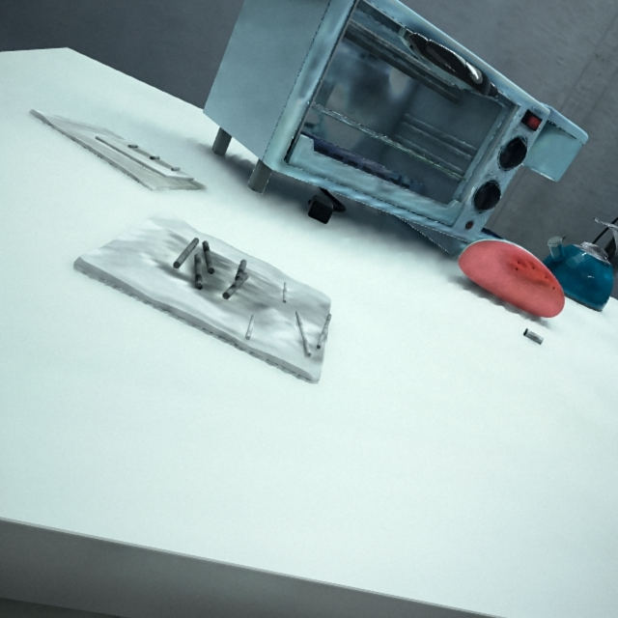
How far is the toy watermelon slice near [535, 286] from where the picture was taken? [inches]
23.3 in
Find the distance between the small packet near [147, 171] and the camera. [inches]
16.7 in
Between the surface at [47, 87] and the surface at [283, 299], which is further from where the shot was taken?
the surface at [47, 87]
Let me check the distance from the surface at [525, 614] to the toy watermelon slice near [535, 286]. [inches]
18.4 in
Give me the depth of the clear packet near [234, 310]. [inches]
10.6 in
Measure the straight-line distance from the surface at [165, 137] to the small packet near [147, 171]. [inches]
7.2 in
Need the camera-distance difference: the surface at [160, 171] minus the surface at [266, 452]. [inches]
9.5 in
